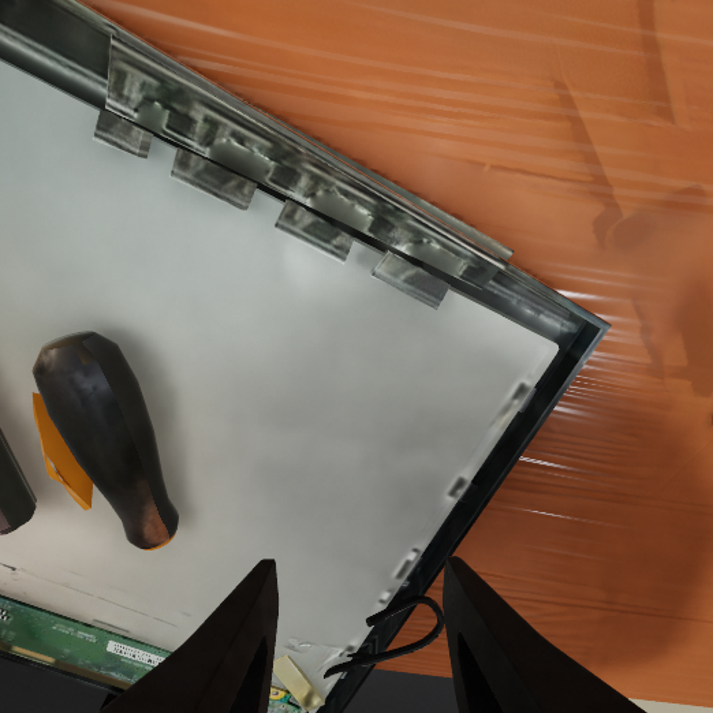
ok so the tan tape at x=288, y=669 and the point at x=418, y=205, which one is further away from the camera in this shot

the tan tape at x=288, y=669

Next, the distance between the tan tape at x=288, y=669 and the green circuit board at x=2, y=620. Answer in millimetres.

117 mm

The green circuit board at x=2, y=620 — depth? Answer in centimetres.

18.2 cm

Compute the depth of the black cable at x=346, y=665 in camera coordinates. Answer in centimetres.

18.7 cm

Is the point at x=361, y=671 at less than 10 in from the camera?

yes

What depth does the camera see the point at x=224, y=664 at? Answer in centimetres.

6.3 cm

